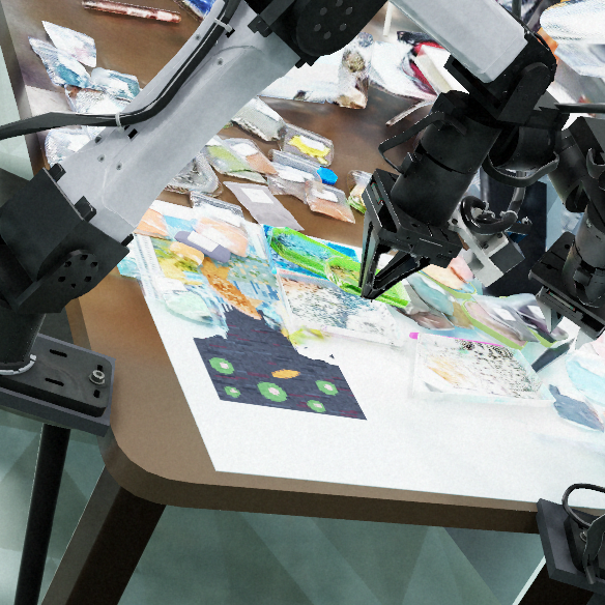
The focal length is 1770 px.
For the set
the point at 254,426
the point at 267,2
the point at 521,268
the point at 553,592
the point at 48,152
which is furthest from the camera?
the point at 553,592

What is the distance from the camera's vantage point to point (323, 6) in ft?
4.194

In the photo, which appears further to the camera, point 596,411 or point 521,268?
point 521,268

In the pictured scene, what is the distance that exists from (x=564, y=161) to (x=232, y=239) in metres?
0.329

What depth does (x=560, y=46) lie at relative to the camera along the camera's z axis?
6.263ft

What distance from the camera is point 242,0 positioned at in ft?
4.276

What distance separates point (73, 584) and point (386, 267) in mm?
459

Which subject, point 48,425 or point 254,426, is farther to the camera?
point 48,425

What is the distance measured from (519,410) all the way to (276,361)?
0.259 m

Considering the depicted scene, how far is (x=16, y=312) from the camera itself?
1.319m

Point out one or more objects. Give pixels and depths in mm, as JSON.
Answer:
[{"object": "white tray", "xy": [332, 312], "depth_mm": 1691}]

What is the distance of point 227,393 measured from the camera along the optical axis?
1.504 metres

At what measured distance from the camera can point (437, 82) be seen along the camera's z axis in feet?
6.412

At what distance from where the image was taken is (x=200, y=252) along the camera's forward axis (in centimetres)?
167.8

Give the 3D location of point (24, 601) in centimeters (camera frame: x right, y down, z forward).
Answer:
(-31.9, 34.3, 202.2)

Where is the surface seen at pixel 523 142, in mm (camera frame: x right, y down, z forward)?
(191, -138, 1545)

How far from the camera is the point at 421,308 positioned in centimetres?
175.8

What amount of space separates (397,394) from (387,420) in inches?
1.99
